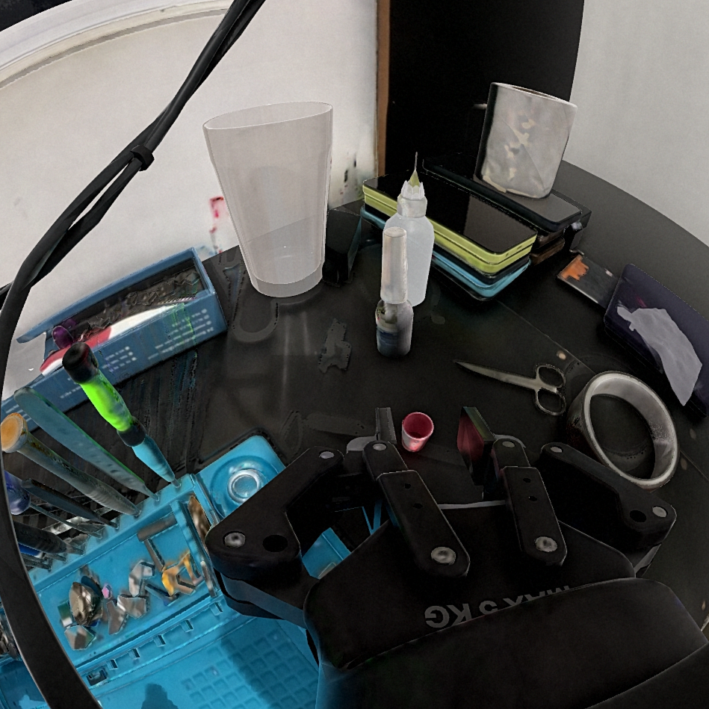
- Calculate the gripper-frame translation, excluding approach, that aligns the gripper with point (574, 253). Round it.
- Right 21cm / up 10cm
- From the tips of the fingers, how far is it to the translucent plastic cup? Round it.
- 15cm
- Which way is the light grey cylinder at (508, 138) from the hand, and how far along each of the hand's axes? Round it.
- Right 10cm / up 20cm / forward 13cm
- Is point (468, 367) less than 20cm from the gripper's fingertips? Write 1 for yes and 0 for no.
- 1
